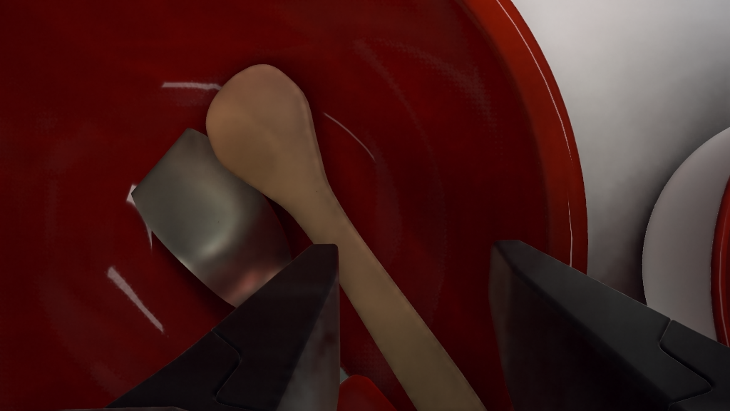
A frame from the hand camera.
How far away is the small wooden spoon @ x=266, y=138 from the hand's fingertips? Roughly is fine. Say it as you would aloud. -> three inches
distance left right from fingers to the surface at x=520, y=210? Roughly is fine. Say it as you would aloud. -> right one inch
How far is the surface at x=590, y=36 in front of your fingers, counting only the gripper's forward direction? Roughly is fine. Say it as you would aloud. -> four inches
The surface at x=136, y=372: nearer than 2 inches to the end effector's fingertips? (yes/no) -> no
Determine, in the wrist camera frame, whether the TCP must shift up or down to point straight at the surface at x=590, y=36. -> up
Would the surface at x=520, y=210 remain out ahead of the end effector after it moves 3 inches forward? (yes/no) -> no
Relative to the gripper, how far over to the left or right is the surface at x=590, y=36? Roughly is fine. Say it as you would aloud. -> right two inches
